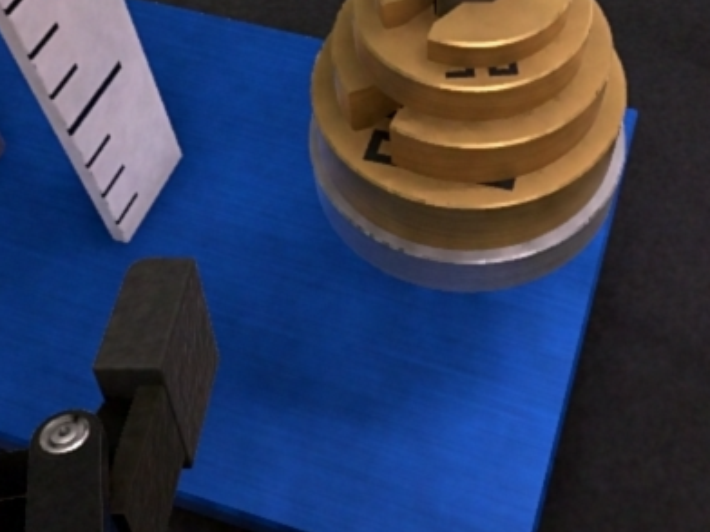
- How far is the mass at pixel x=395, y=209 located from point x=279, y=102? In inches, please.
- 4 inches
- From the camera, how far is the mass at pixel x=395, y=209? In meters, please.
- 0.13 meters
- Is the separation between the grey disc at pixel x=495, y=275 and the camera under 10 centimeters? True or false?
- false
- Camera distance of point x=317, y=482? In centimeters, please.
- 17 centimeters
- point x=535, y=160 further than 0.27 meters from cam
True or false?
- false
